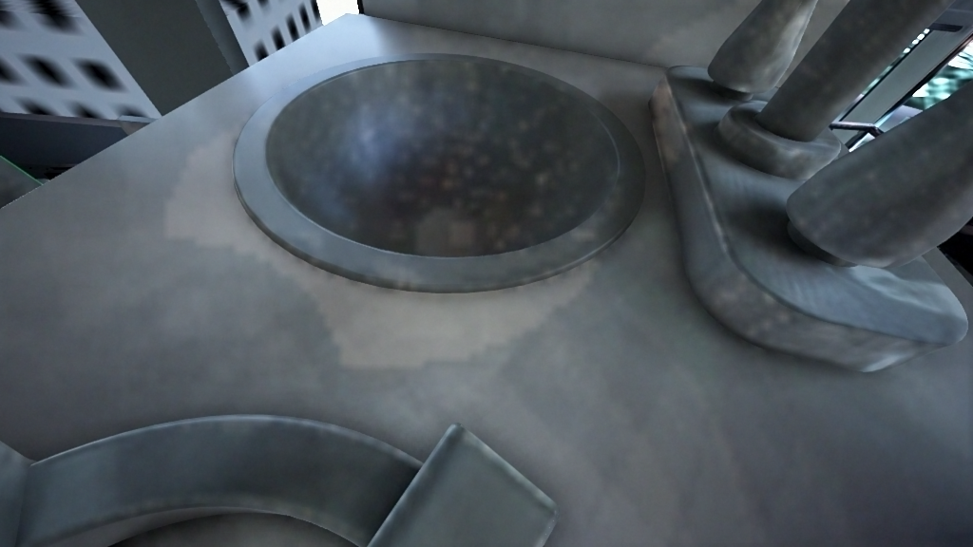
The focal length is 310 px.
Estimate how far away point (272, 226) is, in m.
0.09
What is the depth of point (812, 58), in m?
0.10
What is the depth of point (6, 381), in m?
0.07
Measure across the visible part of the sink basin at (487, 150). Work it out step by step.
Actual size ≈ 15.1 cm
Edges: (233, 173), (645, 173)
Apparent size = 645 - 233 = 412 px
